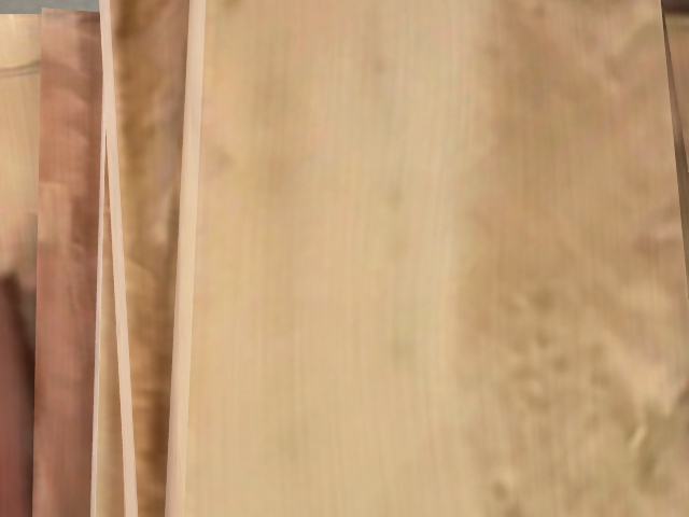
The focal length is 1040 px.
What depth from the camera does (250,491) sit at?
14.1 centimetres

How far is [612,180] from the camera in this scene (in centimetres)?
17.0

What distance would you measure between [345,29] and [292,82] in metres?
0.01

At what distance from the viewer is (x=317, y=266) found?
0.15 meters

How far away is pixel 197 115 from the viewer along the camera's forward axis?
0.518 feet

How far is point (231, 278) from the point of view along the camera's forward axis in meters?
0.15

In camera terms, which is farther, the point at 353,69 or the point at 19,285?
the point at 19,285

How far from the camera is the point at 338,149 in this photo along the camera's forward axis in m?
0.16

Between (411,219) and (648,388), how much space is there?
0.149ft

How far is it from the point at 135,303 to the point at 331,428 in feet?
0.14

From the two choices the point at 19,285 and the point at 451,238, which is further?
the point at 19,285

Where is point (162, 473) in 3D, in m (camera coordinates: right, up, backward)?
(-0.028, -0.033, -0.161)

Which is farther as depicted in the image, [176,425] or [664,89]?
[664,89]

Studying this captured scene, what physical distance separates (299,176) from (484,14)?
0.145 feet

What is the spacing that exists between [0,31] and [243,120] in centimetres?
14.5

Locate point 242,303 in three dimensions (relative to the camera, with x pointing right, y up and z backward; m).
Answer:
(-0.014, -0.006, -0.147)

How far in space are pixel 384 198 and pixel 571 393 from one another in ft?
0.13

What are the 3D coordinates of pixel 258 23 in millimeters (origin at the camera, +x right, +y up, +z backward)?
(-13, 36, -160)

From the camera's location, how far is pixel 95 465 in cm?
21.0

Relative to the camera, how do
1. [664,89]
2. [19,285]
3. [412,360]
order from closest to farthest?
[412,360]
[664,89]
[19,285]

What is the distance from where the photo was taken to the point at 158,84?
0.586 ft

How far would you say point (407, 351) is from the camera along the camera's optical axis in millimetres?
152

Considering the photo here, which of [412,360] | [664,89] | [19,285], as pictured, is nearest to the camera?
[412,360]
